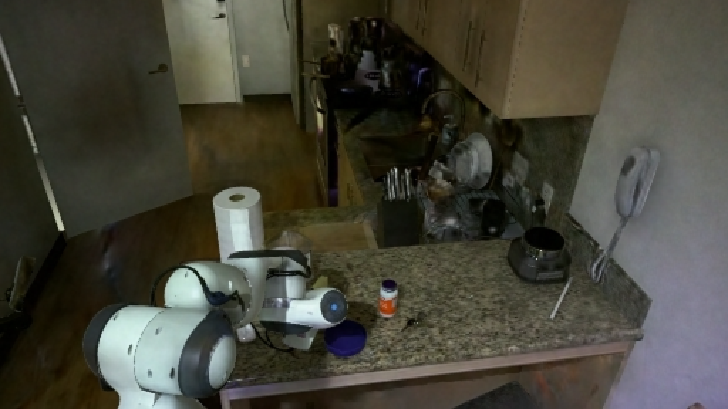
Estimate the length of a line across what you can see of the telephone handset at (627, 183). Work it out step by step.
Real size ≈ 20.6 cm
Opposite edges: (617, 214), (640, 146)
Apparent size = sqrt((640 - 617)^2 + (214 - 146)^2) = 72 px
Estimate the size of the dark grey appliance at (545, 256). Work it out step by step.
Real size ≈ 19.9 cm
Opposite edges: (506, 256), (571, 256)
Apparent size = 571 - 506 = 65 px
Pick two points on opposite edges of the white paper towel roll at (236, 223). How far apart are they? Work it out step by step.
Real size ≈ 13.1 cm
Opposite edges: (216, 226), (262, 220)
Apparent size = sqrt((262 - 216)^2 + (226 - 220)^2) = 46 px
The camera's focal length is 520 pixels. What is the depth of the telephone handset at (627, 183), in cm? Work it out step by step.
Depth = focal length * real size / apparent size = 520 * 20.6 / 72 = 148.8 cm
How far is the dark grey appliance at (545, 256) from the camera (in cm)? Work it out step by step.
Depth = focal length * real size / apparent size = 520 * 19.9 / 65 = 159.2 cm
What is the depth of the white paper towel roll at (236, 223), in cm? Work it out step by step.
Depth = focal length * real size / apparent size = 520 * 13.1 / 46 = 148.1 cm
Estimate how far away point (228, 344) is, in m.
0.703
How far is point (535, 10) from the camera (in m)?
1.413
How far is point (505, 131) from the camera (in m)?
2.161
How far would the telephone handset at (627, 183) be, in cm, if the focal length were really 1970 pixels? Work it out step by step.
Depth = focal length * real size / apparent size = 1970 * 20.6 / 72 = 563.6 cm
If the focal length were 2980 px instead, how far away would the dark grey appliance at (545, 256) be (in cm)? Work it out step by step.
Depth = focal length * real size / apparent size = 2980 * 19.9 / 65 = 912.3 cm
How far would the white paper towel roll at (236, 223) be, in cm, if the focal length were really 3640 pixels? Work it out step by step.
Depth = focal length * real size / apparent size = 3640 * 13.1 / 46 = 1036.6 cm
